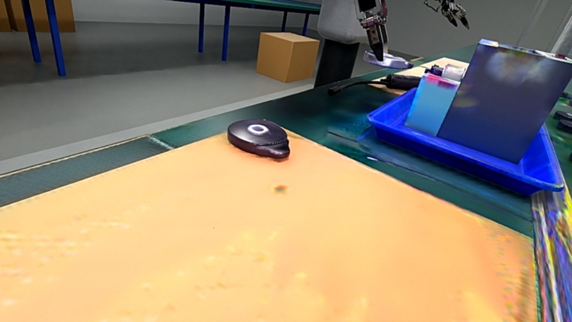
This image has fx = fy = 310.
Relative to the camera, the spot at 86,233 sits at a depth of twenty-two centimetres.
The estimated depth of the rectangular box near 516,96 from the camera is forty-five centimetres.
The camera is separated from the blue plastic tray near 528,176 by thirty-seven centimetres.
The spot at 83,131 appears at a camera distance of one hundred eighty-three centimetres.
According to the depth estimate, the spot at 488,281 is twenty-four centimetres from the camera.
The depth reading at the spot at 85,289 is eighteen centimetres.
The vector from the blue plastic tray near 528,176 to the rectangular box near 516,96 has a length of fifteen centimetres.
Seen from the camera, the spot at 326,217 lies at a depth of twenty-eight centimetres.
